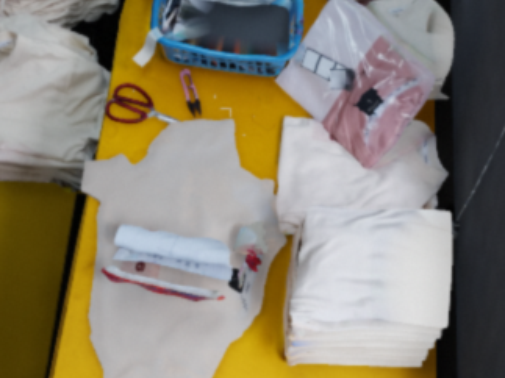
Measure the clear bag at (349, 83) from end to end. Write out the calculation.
True size ≈ 23.2 cm
Edges: (315, 120), (393, 39)
Size in pixels = √((393 − 315)² + (120 − 39)²) = 112 px
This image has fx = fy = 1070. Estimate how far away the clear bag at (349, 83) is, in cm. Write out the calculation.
Depth = focal length × true size / size in pixels = 1070 × 23.2 / 112 = 221.6 cm
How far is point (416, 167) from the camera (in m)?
2.09
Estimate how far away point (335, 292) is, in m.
1.74
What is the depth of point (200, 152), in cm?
206.0
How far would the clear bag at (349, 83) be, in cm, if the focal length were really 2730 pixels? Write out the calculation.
Depth = focal length × true size / size in pixels = 2730 × 23.2 / 112 = 565.5 cm
